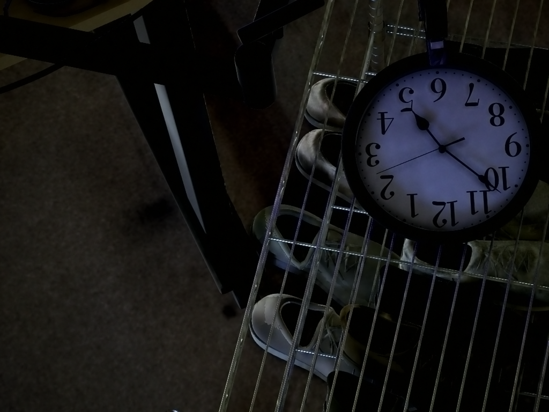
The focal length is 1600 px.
Of the shoe rack at pixel column 376, row 27 and the wall clock at pixel column 462, row 120, which sits deeper in the scene?
Answer: Farther: the shoe rack
Depth order question: does pixel column 49, row 124 come after pixel column 375, row 83 going away from the camera?
Answer: Yep
Tell me the distance between the camera and pixel column 434, row 52. Use feet.
Answer: 6.5 ft.
Q: distance between pixel column 375, row 83 and the shoe rack at pixel column 376, row 27, in feet?
Answer: Straight line: 2.0 ft.
Pixel column 136, row 404 — depth, in feet?
Answer: 8.3 ft.
Let me know the depth of pixel column 94, row 339. Use feet.
Answer: Estimated at 8.5 ft.
